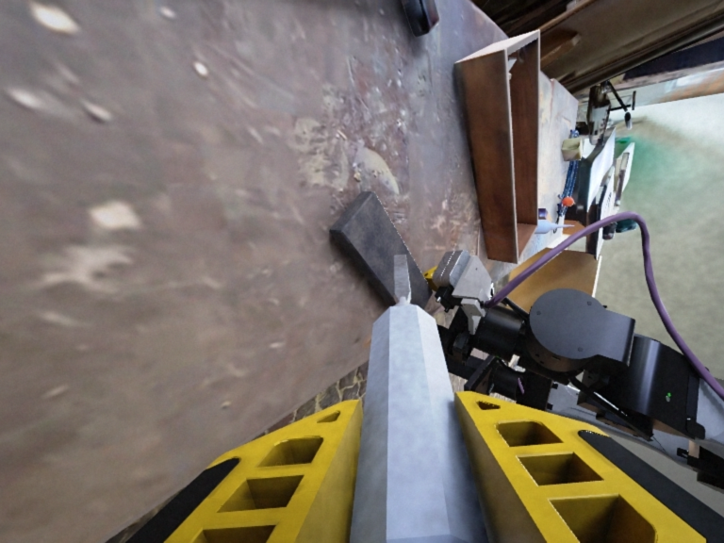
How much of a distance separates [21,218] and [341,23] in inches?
10.18

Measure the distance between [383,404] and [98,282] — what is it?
184 mm

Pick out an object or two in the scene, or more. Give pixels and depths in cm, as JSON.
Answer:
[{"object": "open wooden box", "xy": [501, 106], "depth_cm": 35.1}, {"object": "chisel", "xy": [408, 392], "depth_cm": 8.2}, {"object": "hammer", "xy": [417, 13], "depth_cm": 28.9}]

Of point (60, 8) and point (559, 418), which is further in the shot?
point (60, 8)

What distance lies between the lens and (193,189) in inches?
8.13

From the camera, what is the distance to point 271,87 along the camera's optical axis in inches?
8.95

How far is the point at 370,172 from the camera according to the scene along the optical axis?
0.992 feet

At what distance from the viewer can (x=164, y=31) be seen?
18.6 centimetres

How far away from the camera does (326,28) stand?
0.248 metres

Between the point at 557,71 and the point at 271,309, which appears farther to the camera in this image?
the point at 557,71

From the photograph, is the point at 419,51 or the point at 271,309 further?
the point at 419,51

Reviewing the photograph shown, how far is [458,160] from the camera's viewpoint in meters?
0.415

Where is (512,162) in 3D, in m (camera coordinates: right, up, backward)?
(0.231, 0.163, -0.387)

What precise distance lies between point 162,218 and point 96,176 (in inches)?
1.30

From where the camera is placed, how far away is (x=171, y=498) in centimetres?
95.7

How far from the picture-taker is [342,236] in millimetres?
266

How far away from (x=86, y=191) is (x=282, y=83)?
0.472ft

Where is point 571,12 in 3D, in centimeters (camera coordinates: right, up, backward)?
(74.9, 91.1, -87.2)
